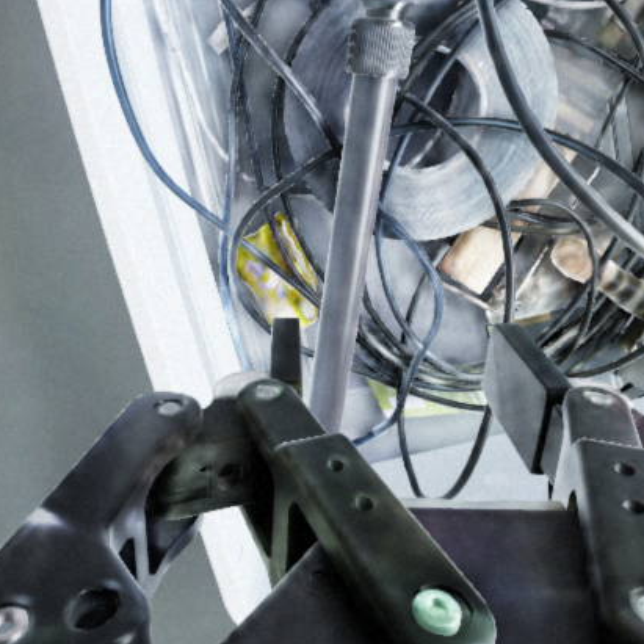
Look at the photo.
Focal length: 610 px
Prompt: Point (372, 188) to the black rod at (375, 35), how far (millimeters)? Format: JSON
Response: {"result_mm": 78}

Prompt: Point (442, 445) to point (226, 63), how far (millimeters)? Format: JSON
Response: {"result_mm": 310}

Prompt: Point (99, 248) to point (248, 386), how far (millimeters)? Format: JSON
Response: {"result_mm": 337}

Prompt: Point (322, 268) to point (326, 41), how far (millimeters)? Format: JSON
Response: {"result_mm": 153}

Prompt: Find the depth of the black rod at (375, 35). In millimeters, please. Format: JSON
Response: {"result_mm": 294}

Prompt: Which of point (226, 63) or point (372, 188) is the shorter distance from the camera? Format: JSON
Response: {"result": "point (372, 188)"}

